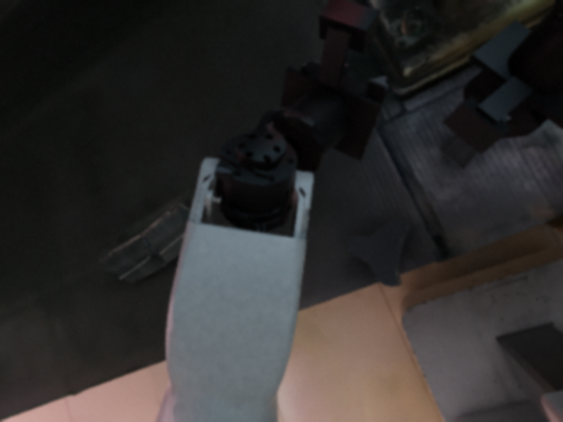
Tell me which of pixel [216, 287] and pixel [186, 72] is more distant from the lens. Pixel [186, 72].
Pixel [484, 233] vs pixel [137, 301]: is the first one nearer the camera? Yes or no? Yes.
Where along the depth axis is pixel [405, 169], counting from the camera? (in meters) Approximately 0.505 m.
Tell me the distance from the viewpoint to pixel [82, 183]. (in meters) Approximately 0.664 m.
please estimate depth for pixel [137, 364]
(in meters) Approximately 0.608 m.
